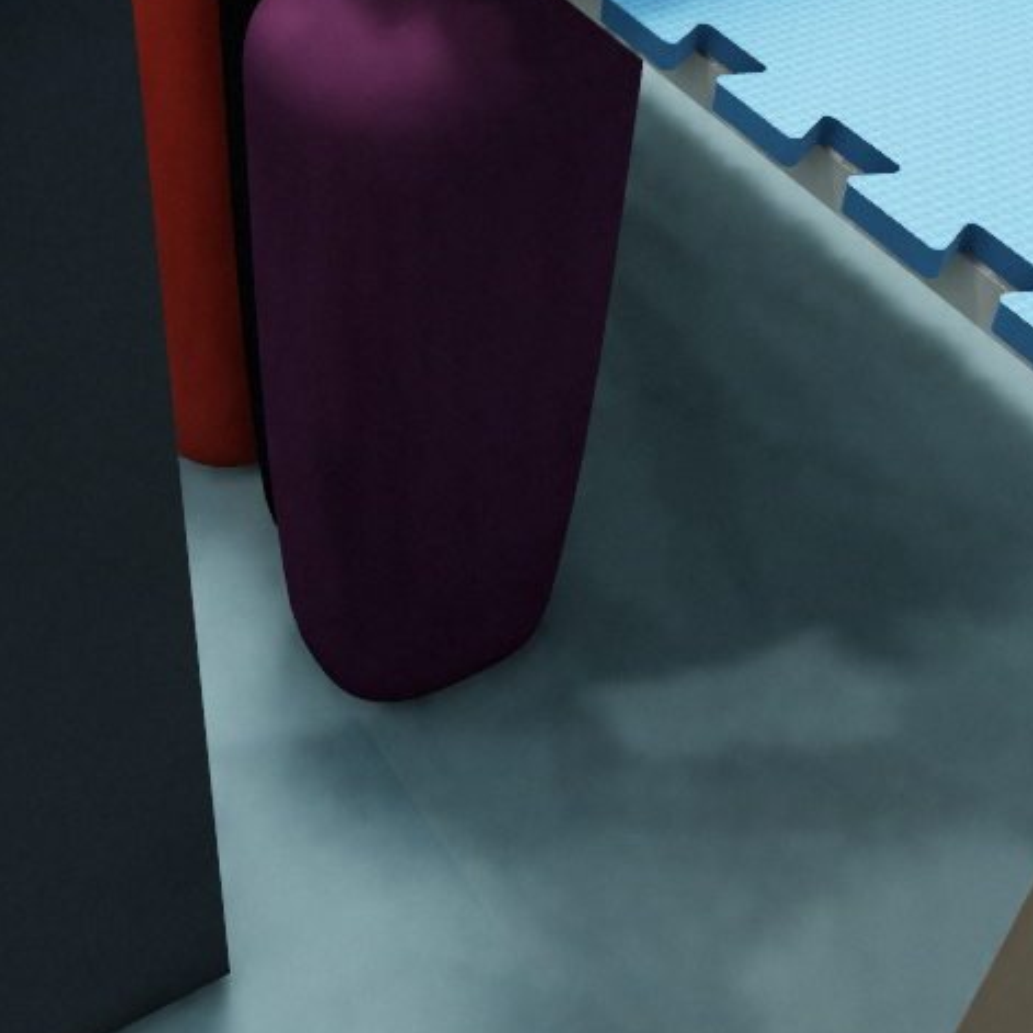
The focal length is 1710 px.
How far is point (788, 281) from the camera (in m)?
1.211
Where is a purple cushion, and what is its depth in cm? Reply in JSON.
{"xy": [419, 292], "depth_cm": 73.1}
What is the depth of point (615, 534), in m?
1.043
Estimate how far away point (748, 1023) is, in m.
0.822
